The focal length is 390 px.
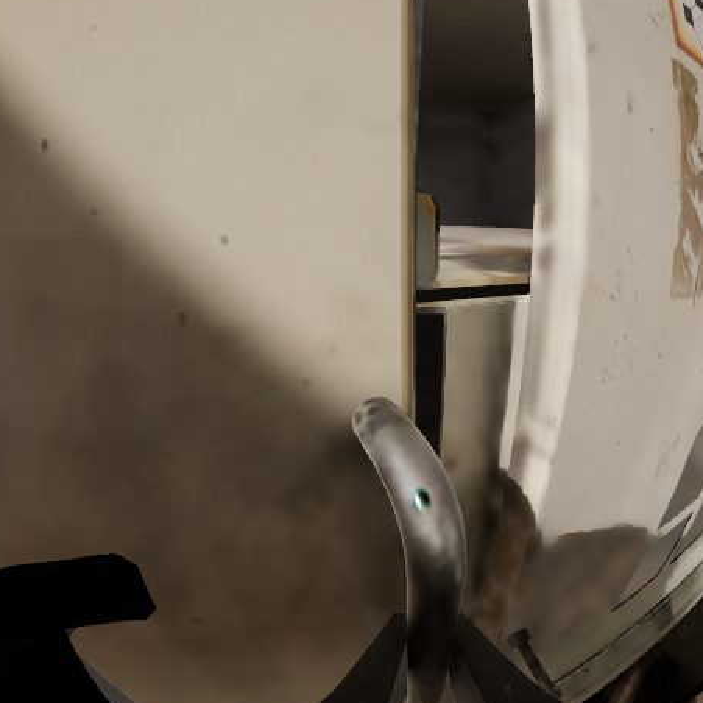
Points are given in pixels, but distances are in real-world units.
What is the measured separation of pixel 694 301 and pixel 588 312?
0.255 ft

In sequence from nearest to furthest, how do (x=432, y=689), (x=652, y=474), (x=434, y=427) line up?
1. (x=432, y=689)
2. (x=652, y=474)
3. (x=434, y=427)

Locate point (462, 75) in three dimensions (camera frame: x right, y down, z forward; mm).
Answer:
(448, -1240, 1382)

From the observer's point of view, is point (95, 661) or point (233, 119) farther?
point (95, 661)

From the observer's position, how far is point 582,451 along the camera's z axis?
121 millimetres

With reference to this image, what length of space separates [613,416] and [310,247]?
4.90 inches

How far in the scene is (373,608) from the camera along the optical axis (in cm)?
11.7

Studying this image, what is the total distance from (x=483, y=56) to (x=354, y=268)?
1629 mm

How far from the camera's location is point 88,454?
0.074 meters

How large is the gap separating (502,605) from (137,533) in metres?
0.164

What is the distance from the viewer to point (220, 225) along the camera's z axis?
0.069 meters

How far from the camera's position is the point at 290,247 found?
0.242 ft

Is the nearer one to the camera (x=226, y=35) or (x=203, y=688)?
(x=226, y=35)

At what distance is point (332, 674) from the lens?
0.128 metres

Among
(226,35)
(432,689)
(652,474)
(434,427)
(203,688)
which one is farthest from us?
(434,427)

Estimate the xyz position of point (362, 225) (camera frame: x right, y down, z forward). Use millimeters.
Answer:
(2, -26, 76)

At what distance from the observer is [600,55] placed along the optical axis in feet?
0.241

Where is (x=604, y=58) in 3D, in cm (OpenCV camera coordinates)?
(7.1, -8.9, 7.4)

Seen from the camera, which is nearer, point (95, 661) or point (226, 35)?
point (226, 35)

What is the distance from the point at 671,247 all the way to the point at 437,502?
0.128m

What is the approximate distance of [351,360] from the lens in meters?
0.085

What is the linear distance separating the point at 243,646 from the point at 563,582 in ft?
0.525

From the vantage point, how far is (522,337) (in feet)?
0.451
